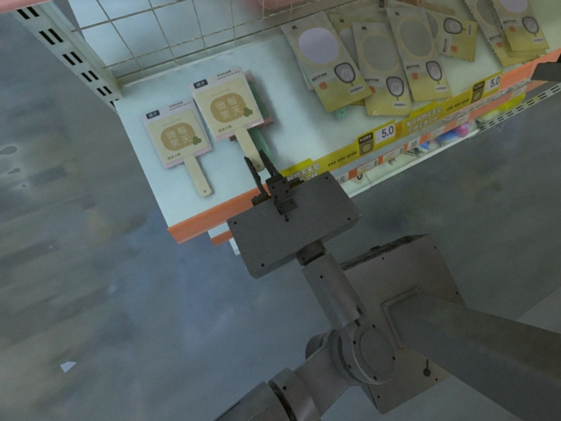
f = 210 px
How far does the camera sit from the spot at <227, 411>?
Options: 50.7 cm | 31.9 cm | 20.0 cm
20.0 cm
What's the depth of the packaged hand mirror at pixel <518, 29> in this frame?
Options: 13.6 cm | 26.2 cm | 50.6 cm
50.6 cm
Please determine how far apart the packaged hand mirror at pixel <518, 29> and the yellow mirror packet at pixel <452, 40> are.
Options: 7.5 cm | 16.4 cm | 78.0 cm | 35.8 cm
16.4 cm
How far into the scene is the spot at <93, 76>, counting from the camera?
Options: 21.6 cm | 55.8 cm | 13.5 cm | 34.7 cm
34.7 cm
How much is the distance from the cream square mirror at pixel <234, 103> to the spot at <227, 411>?
Options: 63.2 cm | 41.5 cm
41.5 cm
Would you say the cream square mirror at pixel <234, 103> lies more than 90 cm from where the camera is?
Options: No | Yes
No
How far would I have to move to get from the spot at <375, 368> to the spot at <370, 369> in a straight line, in cm?
0.5 cm
Tell me the distance from the camera to the yellow mirror packet at pixel <452, 40>.
Options: 24.0 cm | 50.1 cm
50.1 cm
